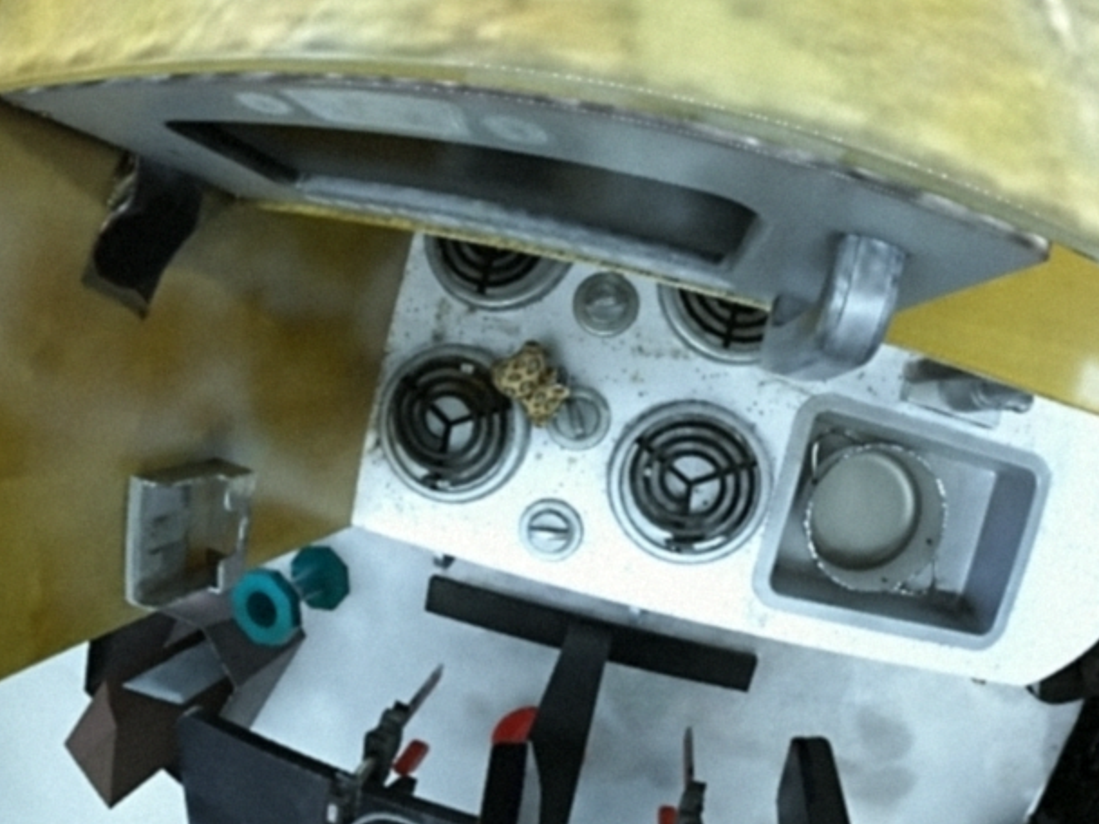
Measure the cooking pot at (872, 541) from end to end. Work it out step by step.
Actual size ≈ 13.1 cm
Edge pixels: (861, 590), (884, 442)
Apparent size = √((884 − 861)² + (590 − 442)²) = 150 px
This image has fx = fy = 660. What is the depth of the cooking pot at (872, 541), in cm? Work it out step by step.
Depth = focal length × actual size ÷ apparent size = 660 × 13.1 ÷ 150 = 57.6 cm
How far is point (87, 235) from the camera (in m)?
0.192
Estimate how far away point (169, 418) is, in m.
0.279
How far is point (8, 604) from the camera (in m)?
0.182
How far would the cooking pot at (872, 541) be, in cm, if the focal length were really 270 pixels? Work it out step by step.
Depth = focal length × actual size ÷ apparent size = 270 × 13.1 ÷ 150 = 23.6 cm
